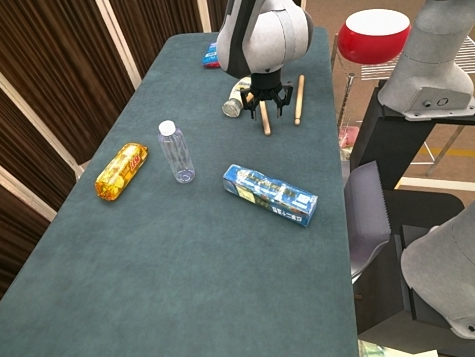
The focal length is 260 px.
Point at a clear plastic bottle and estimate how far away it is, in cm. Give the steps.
Position in the image: (178, 145)
Edge pixels: (166, 159), (188, 151)
Size in pixels = √((188 - 166)² + (159 - 151)²) = 23 px
Physical size ≈ 5.5 cm
Depth = focal length × physical size / size in pixels = 260 × 5.5 / 23 = 62.2 cm
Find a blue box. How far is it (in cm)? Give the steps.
Position in the image: (268, 194)
Edge pixels: (225, 172), (313, 212)
Size in pixels = √((313 - 225)² + (212 - 172)²) = 97 px
Physical size ≈ 21.1 cm
Depth = focal length × physical size / size in pixels = 260 × 21.1 / 97 = 56.6 cm
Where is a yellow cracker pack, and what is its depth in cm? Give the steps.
Position in the image: (131, 151)
Edge pixels: (100, 196), (139, 144)
Size in pixels = √((139 - 100)² + (196 - 144)²) = 65 px
Physical size ≈ 18.3 cm
Depth = focal length × physical size / size in pixels = 260 × 18.3 / 65 = 73.2 cm
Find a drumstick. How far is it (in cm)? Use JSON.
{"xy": [297, 116], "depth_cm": 76.9}
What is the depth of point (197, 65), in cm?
106.7
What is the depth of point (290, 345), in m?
0.44
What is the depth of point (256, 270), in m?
0.53
